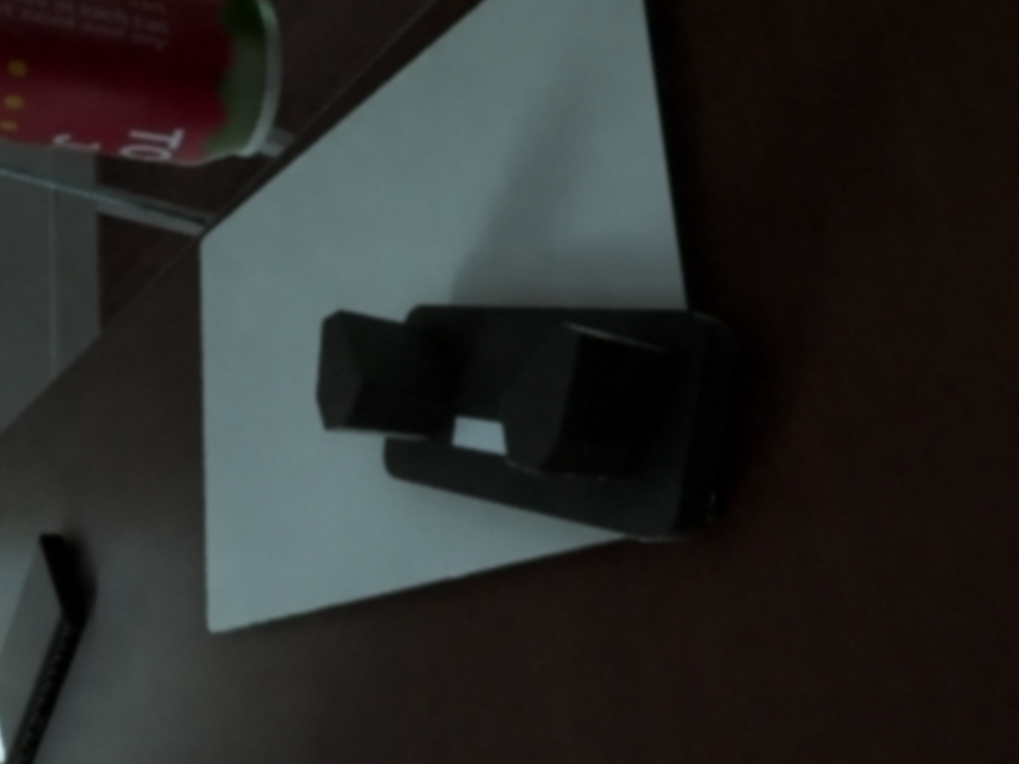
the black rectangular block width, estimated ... 6.1cm
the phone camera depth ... 55.7cm
